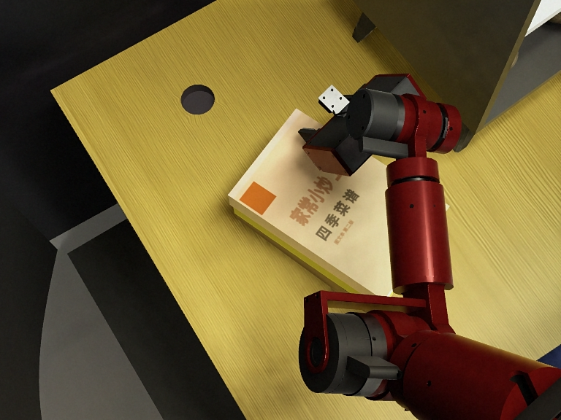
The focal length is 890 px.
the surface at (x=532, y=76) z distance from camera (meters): 1.31
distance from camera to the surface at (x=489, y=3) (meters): 1.05
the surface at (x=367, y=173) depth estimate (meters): 1.28
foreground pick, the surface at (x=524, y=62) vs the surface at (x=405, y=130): surface at (x=405, y=130)
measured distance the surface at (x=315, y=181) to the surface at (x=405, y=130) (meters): 0.32
